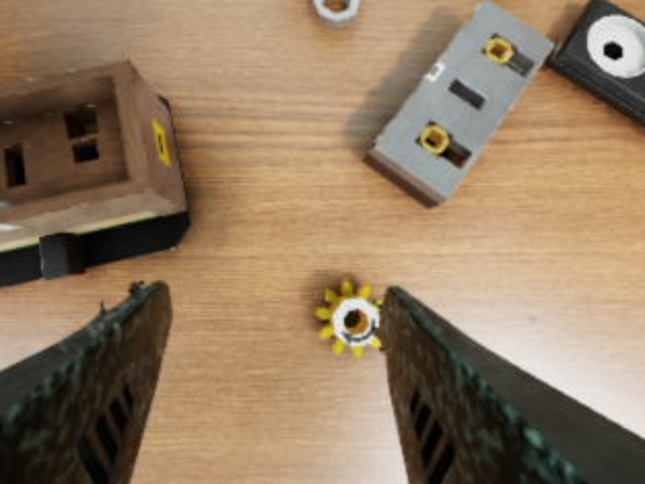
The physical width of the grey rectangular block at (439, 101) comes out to 4.9cm.
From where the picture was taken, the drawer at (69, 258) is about 17.4cm away.
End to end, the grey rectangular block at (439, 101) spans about 12.0cm.
